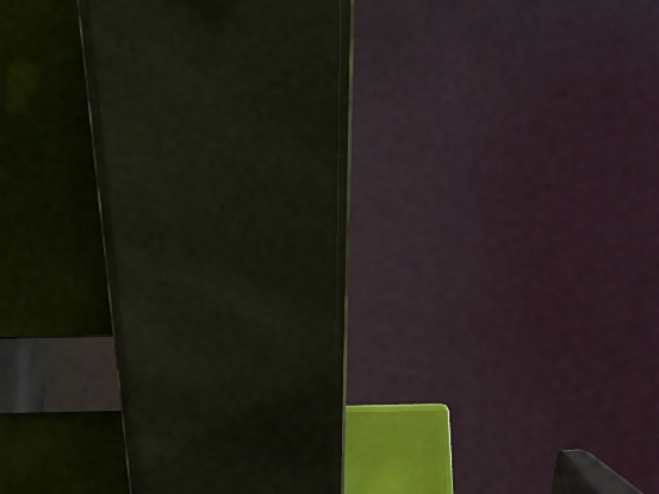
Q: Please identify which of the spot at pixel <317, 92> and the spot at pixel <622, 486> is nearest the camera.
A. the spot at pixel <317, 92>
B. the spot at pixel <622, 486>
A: B. the spot at pixel <622, 486>
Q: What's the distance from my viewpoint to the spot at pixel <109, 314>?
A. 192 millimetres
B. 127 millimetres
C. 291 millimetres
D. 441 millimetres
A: A. 192 millimetres
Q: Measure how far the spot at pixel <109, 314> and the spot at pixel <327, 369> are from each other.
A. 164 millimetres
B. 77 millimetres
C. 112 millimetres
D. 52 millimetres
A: D. 52 millimetres
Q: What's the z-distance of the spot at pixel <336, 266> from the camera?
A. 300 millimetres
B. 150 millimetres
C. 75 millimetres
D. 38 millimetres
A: B. 150 millimetres
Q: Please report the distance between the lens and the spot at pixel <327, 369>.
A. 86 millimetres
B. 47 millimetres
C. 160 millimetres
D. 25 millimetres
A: C. 160 millimetres
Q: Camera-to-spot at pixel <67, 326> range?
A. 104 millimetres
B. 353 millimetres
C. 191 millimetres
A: C. 191 millimetres
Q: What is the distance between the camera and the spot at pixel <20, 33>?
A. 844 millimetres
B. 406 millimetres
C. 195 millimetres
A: C. 195 millimetres
